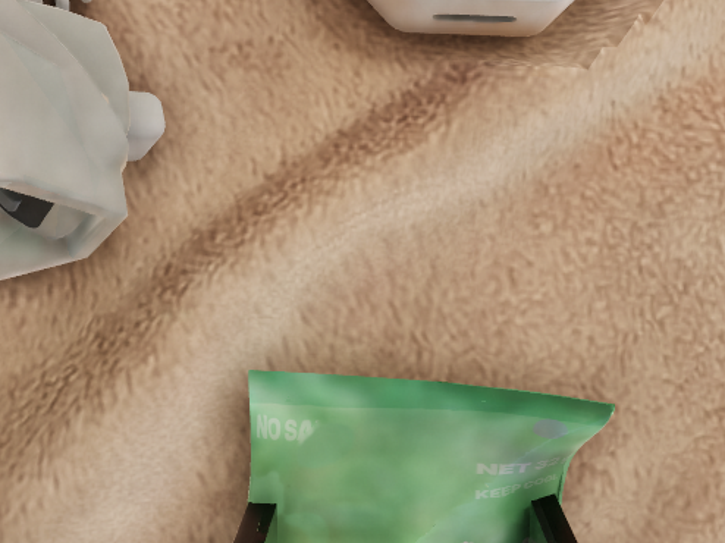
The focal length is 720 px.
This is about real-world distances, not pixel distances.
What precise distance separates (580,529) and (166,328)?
123 mm

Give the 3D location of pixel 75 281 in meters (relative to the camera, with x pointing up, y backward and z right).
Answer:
(-0.003, -0.197, -0.077)

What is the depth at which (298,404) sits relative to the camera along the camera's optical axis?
6.70 inches

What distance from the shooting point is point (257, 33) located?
193 mm

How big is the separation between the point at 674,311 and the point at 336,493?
4.07 inches

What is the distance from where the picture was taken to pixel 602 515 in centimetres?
19.7

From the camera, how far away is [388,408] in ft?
0.553

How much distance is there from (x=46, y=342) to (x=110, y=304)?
0.021 metres

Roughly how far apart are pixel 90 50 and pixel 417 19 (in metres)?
0.079

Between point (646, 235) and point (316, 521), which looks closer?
point (316, 521)

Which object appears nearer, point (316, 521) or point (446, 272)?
point (316, 521)

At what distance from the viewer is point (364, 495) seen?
168 millimetres

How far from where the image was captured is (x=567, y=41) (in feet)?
0.629

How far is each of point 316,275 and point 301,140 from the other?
0.037 meters

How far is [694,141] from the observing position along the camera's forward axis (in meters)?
0.190

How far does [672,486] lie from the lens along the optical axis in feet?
0.644

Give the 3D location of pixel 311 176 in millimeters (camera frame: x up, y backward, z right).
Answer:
(24, -185, -13)

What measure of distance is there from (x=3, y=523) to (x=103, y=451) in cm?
3.0

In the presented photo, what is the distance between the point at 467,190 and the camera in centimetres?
18.7

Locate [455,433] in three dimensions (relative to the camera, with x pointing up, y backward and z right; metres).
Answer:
(-0.038, -0.168, 0.022)
